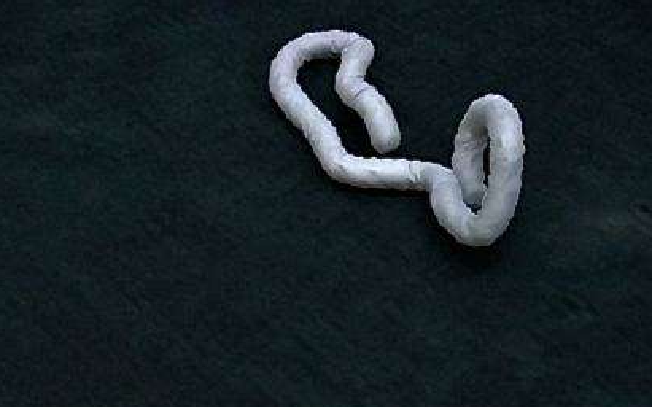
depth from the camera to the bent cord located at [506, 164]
About 40.2 cm from the camera.

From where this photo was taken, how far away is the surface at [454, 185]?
The depth is 42.7 cm.

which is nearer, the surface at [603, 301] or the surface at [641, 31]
The surface at [603, 301] is nearer.

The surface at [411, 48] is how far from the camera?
50.3 cm, roughly.

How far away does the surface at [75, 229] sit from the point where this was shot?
About 44.5 cm.

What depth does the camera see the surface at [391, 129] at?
Depth: 45.5 cm.

